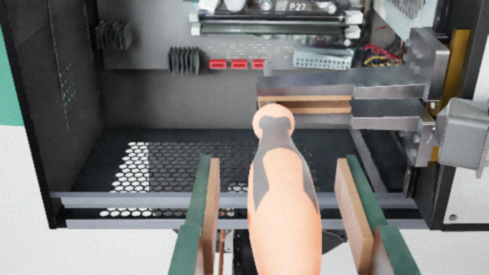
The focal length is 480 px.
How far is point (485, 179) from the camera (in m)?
0.247
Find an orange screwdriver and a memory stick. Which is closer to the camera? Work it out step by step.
Orange screwdriver: at (277, 196), depth: about 15.4 cm
Memory stick: at (265, 30), depth: about 42.2 cm
Compare the depths: 15.4 < 42.2
Answer: orange screwdriver
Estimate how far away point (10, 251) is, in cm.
158.6
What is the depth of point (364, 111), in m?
0.246
